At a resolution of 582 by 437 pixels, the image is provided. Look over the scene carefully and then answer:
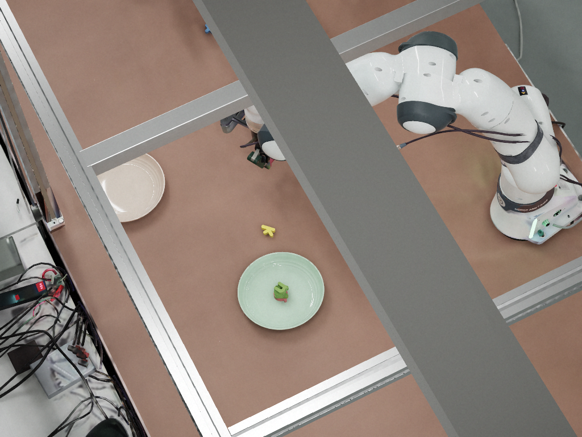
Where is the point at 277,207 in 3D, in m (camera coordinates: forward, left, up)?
(4.490, 0.032, 0.025)

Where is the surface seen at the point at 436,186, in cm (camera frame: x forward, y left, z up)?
(449.3, -34.4, 7.4)

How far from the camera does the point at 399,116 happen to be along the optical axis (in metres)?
3.900

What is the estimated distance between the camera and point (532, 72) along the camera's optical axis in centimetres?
550.4

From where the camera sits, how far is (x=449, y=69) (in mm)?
3910

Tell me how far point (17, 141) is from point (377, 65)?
83.4cm

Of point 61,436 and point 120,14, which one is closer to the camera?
point 61,436

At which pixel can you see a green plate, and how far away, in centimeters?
(249, 299), 437.6 centimeters

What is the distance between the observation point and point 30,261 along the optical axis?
4.472 meters

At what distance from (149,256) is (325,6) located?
805 mm

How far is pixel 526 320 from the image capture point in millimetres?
4318

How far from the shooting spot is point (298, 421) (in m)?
2.989

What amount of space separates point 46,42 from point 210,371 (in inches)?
39.24

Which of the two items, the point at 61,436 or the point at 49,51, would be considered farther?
the point at 49,51

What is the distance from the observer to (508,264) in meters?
4.387

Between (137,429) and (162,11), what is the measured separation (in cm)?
112.1

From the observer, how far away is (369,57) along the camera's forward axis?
12.880 feet
